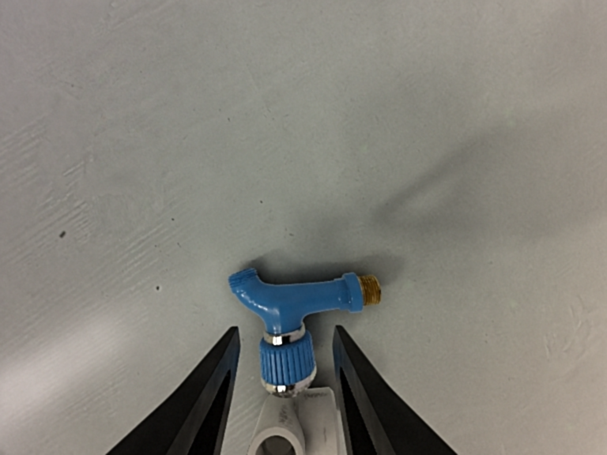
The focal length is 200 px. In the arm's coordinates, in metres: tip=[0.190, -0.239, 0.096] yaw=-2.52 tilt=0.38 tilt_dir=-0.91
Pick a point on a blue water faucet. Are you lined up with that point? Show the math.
Blue water faucet: pixel (272, 306)
Spot straight below the gripper: (289, 294)
Error right in the picture ≈ -0.010 m
Error up in the picture ≈ -0.006 m
Picture right, in the arm's axes = (cos(yaw), sin(yaw)) = (cos(-2.52), sin(-2.52)) = (-0.813, -0.582)
Picture up, in the arm's axes = (-sin(yaw), cos(yaw)) = (0.582, -0.813)
Move = error right × picture right + error up × picture up = -0.010 × (-0.813, -0.582) + (-0.006) × (0.582, -0.813) = (0.005, 0.011) m
New position = tip + move = (0.190, -0.239) + (0.005, 0.011) = (0.195, -0.228) m
Distance to move = √(0.005² + 0.011²) = 0.012 m
Lined up (within 0.02 m)? 0.012 < 0.02, so yes
